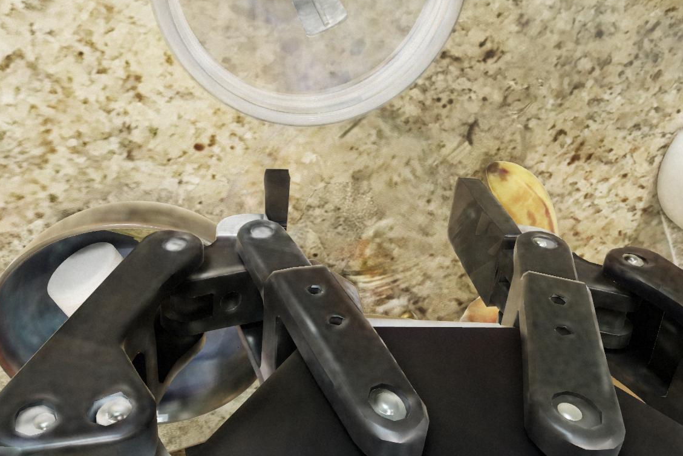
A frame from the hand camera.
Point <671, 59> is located 31.3 cm from the end effector's fingertips.
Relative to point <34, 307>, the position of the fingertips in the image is higher.
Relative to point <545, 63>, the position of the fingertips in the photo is lower.
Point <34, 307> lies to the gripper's left.
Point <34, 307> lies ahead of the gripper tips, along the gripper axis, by 16.5 cm.
